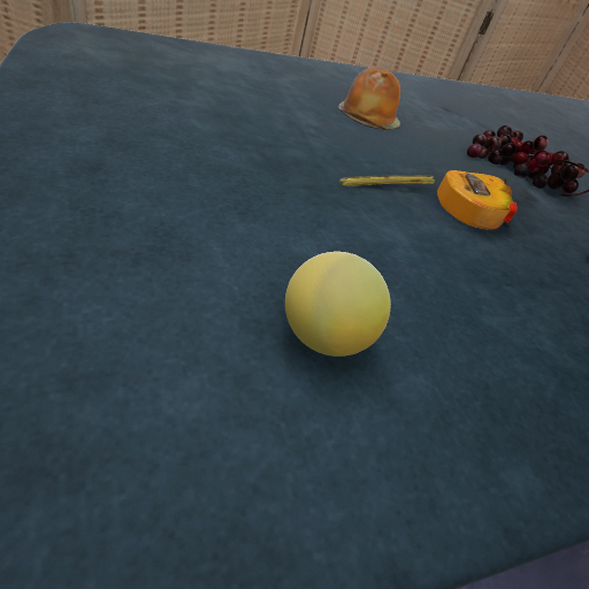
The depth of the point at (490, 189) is 41 cm.
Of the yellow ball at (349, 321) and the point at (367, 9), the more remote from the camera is the point at (367, 9).
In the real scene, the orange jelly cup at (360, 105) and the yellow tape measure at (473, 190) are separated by 20 cm, point to point.
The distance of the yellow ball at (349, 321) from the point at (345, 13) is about 110 cm.
